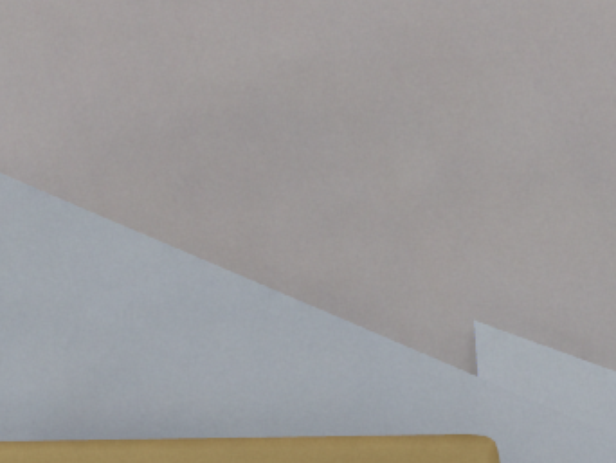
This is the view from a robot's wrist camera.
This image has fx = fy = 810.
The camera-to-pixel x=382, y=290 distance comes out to 14.0 cm.
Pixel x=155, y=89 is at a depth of 15.3 cm.
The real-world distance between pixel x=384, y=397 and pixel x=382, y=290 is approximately 1.9 cm.
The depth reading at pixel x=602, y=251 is 14.6 cm.
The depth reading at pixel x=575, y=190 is 15.1 cm.
